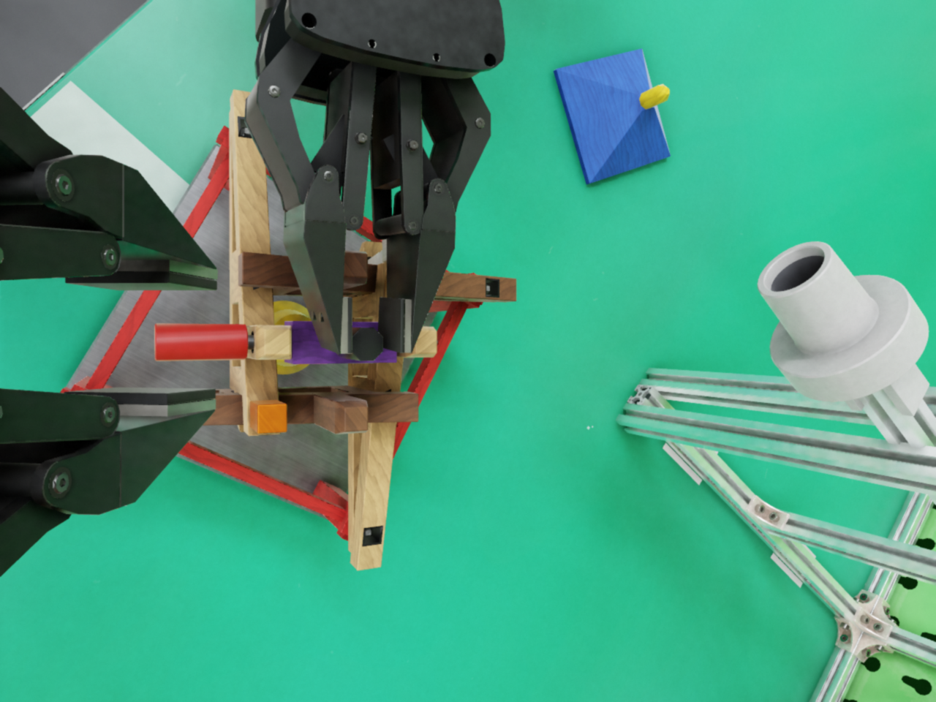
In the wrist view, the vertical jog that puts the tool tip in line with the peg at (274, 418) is 33 mm down.
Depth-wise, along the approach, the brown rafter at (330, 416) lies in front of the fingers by 116 mm.
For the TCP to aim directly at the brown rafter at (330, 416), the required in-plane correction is 6 mm to the right and 34 mm down.
